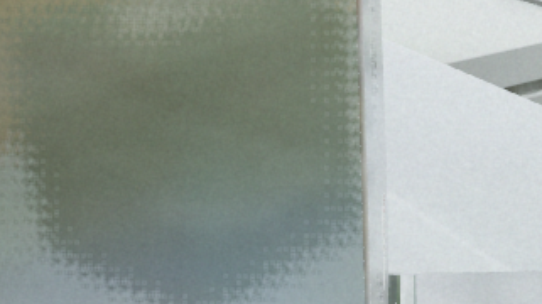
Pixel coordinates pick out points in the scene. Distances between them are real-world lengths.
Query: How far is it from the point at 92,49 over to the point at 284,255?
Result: 5.9 cm
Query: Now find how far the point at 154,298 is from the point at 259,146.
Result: 4.5 cm
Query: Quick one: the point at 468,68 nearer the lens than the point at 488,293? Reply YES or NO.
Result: NO
